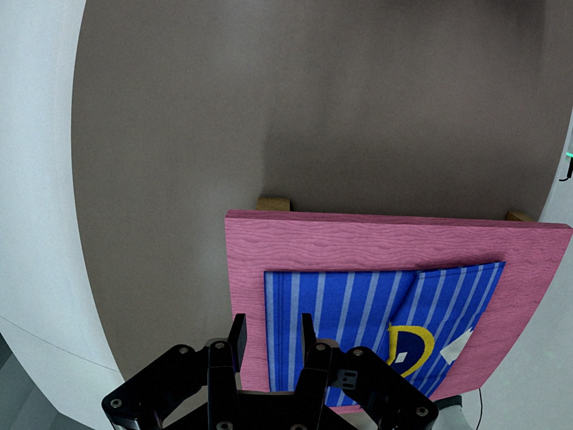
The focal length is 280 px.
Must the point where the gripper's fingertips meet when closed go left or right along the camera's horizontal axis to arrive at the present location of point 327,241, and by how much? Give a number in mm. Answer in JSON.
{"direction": "right", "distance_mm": 47}

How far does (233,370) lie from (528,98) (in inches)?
19.52

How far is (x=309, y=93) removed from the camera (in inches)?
11.84

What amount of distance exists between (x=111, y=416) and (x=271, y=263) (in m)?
0.202

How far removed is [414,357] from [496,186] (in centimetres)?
28.3

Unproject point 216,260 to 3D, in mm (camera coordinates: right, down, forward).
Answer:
(-102, 67, 394)

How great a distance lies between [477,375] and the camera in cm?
38.1

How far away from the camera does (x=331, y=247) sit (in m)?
0.258

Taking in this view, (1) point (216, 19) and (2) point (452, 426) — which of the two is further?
(2) point (452, 426)

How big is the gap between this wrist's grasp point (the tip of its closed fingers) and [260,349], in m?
0.175

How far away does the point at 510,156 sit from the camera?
1.059 ft

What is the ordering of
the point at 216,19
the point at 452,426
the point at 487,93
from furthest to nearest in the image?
the point at 452,426
the point at 487,93
the point at 216,19

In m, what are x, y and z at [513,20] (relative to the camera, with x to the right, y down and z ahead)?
(0.332, -0.284, 0.236)

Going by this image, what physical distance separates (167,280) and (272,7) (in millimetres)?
416

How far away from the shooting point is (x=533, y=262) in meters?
0.273

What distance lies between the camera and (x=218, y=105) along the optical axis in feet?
1.003

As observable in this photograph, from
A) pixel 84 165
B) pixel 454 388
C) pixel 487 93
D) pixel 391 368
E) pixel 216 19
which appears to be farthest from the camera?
pixel 454 388

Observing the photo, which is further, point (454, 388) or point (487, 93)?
point (454, 388)

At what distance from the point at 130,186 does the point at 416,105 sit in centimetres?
39.7

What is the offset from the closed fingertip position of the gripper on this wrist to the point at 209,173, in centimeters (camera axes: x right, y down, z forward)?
(-8.9, -12.6, 16.4)

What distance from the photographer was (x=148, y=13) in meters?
0.252

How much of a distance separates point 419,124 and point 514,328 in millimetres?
377

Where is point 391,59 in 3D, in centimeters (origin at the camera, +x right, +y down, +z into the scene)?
(12.5, -18.6, 28.0)

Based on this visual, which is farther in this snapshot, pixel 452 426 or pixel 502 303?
pixel 452 426

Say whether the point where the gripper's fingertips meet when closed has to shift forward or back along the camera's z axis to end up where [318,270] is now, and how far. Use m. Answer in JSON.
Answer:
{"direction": "forward", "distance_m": 0.093}

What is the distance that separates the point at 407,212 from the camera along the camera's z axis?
361 millimetres

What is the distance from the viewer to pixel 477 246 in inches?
10.22
